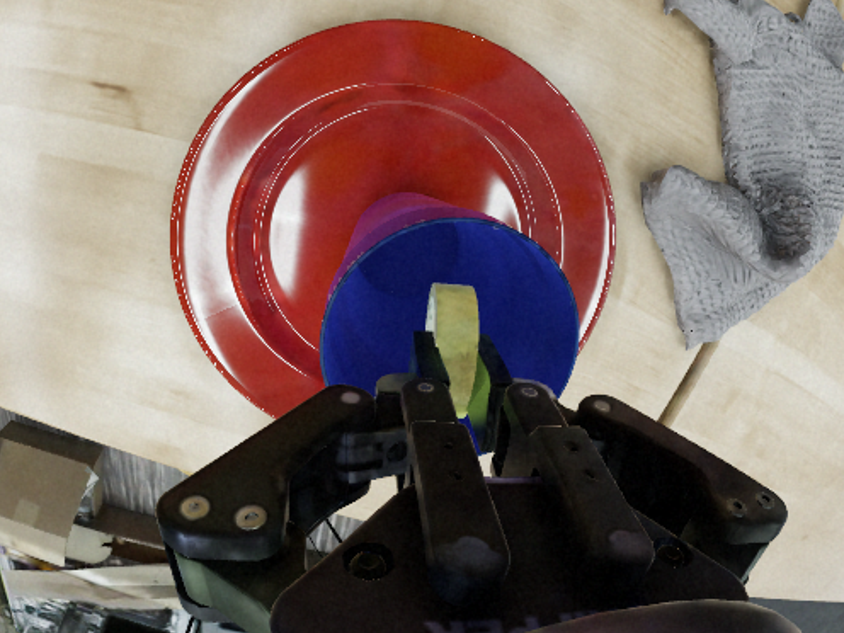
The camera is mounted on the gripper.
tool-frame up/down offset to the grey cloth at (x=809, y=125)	Up by 124 millimetres.
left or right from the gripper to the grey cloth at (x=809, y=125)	Right.
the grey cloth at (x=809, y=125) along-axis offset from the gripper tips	136 millimetres.
